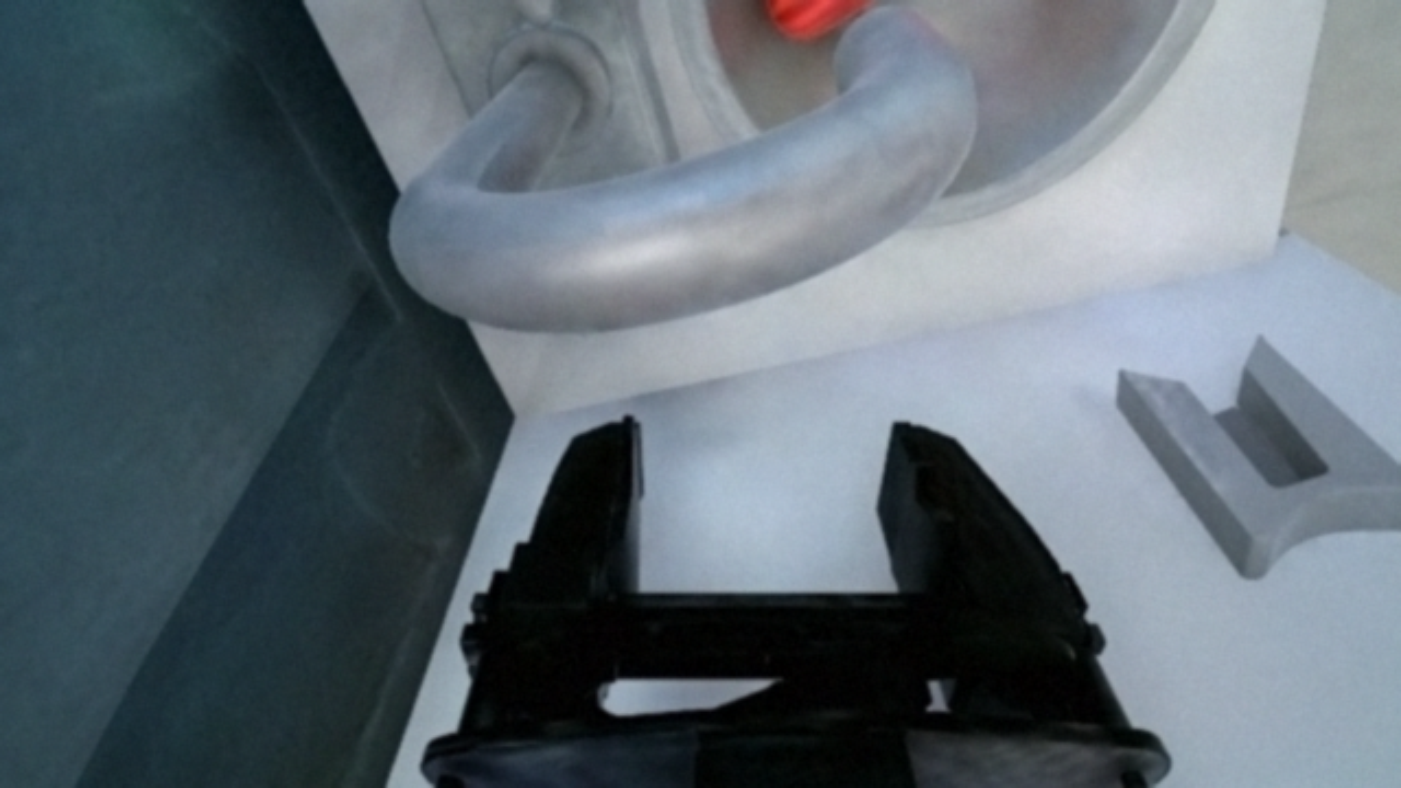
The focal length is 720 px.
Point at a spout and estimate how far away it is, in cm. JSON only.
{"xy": [789, 213], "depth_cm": 8.4}
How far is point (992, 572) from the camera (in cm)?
11.2
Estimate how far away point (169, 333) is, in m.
0.21
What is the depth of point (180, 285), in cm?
21.6
